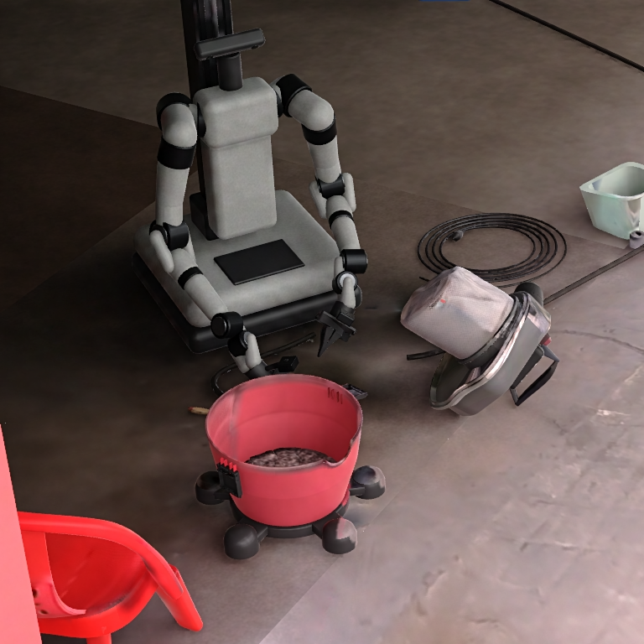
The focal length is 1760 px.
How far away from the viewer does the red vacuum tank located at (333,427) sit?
4.06 m
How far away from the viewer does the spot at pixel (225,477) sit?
3.86 m
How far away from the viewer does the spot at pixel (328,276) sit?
4.59 m
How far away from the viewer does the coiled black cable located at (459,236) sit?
5.00 m
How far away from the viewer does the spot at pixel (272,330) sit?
4.59 m
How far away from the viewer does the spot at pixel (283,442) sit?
4.12 m
